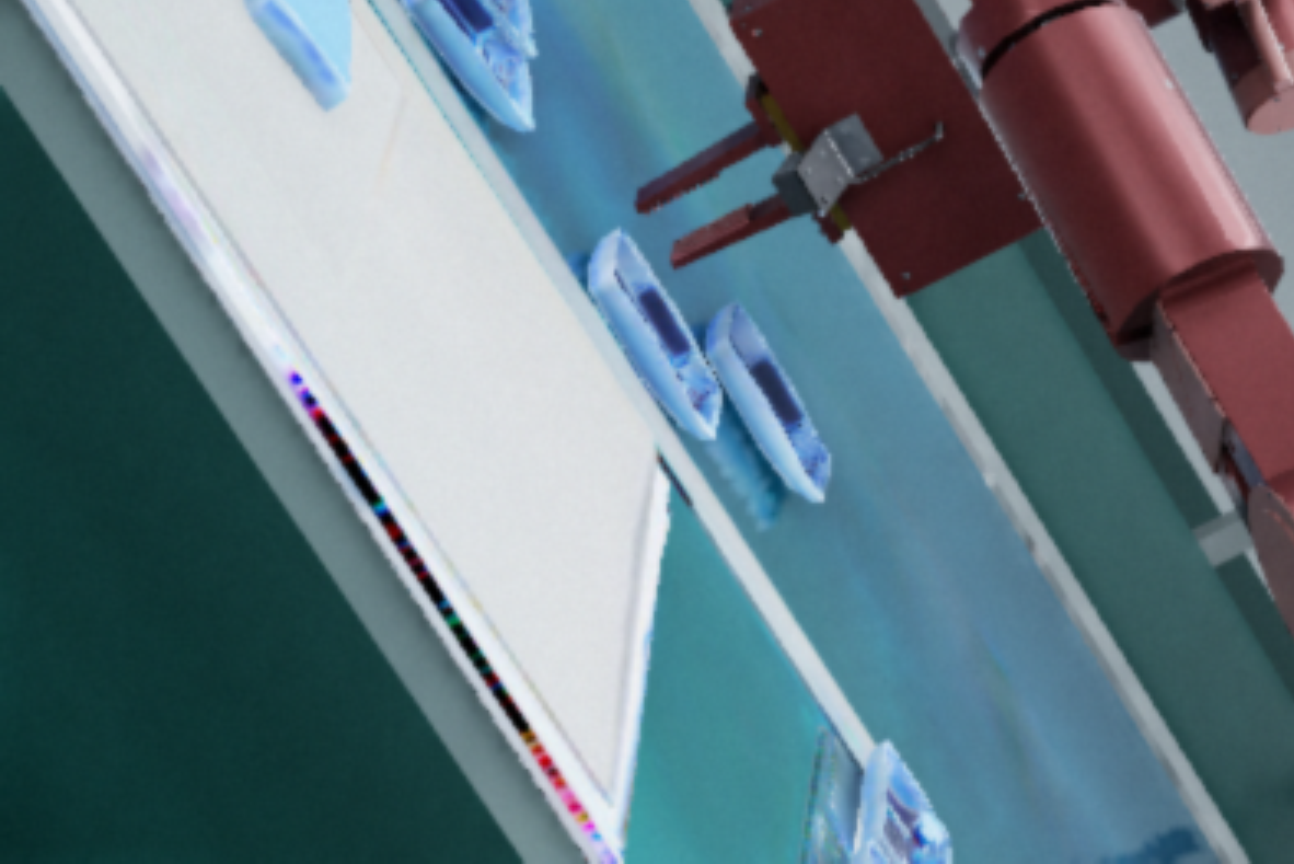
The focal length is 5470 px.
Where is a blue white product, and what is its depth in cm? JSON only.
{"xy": [678, 366], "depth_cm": 267.3}
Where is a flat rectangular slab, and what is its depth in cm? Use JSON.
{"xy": [333, 257], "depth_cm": 221.9}
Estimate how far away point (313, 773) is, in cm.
409.5
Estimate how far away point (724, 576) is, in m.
2.590
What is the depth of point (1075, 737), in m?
3.093
